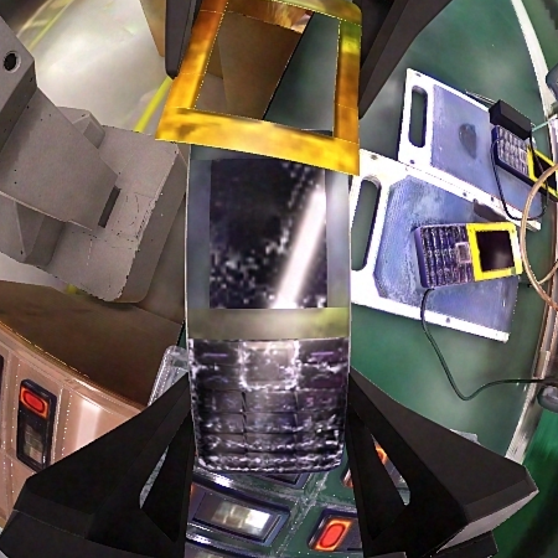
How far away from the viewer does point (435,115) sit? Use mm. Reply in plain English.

Point (435,115) is at a depth of 273 millimetres.

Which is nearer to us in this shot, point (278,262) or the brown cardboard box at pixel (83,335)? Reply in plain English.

When point (278,262) and the brown cardboard box at pixel (83,335) are compared by distance to the camera, the closer is point (278,262).

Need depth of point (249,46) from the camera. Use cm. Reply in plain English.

The estimated depth of point (249,46) from the camera is 59.6 centimetres.

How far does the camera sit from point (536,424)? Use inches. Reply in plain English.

The distance from the camera to point (536,424) is 10.4 inches.

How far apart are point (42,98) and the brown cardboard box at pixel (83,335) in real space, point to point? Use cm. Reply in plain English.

distance from point (42,98) to the brown cardboard box at pixel (83,335) is roughly 41.3 centimetres

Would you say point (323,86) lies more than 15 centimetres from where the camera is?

Yes.

